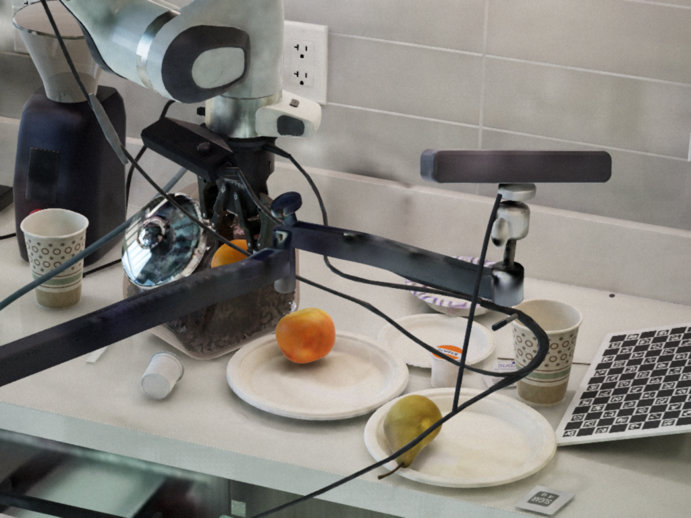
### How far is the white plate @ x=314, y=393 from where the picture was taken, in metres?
2.36

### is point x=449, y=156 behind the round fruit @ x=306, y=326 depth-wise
Nope.

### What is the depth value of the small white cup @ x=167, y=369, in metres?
2.35

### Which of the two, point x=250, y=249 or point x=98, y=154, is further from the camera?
point x=98, y=154

